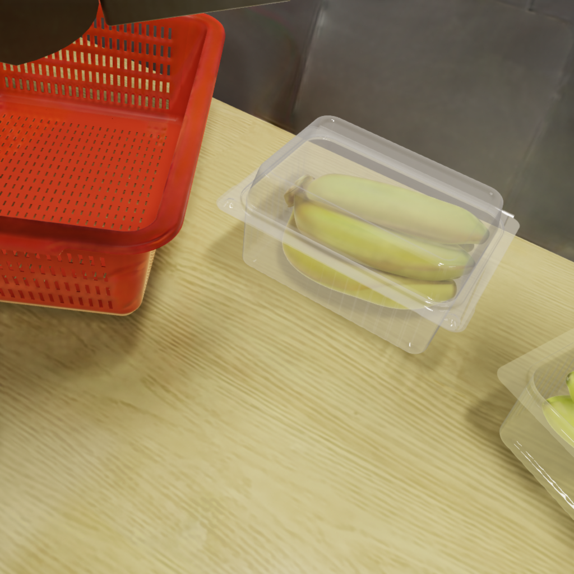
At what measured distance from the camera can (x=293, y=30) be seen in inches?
25.22

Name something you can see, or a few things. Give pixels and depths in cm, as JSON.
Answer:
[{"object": "red plastic basket", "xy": [116, 258], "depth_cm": 41.7}]

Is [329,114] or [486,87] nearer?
[486,87]

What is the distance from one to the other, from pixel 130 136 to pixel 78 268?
25.3 centimetres

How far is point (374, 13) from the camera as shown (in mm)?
593

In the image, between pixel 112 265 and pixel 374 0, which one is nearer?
pixel 112 265

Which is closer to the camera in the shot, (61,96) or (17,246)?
(17,246)

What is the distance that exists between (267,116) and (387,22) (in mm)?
176

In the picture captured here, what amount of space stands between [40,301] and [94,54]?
0.954 ft

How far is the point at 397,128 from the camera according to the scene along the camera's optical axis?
642mm

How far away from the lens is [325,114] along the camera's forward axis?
0.672 m

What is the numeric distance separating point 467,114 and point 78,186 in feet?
1.221

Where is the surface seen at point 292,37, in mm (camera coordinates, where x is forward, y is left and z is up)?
(645, -6, 254)

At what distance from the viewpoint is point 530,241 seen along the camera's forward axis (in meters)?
0.639

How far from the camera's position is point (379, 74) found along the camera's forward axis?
62.2 cm

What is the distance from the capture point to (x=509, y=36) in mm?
552

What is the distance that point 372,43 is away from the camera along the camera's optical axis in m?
0.609

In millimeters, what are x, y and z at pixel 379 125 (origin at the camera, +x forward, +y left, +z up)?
(650, -95, 165)
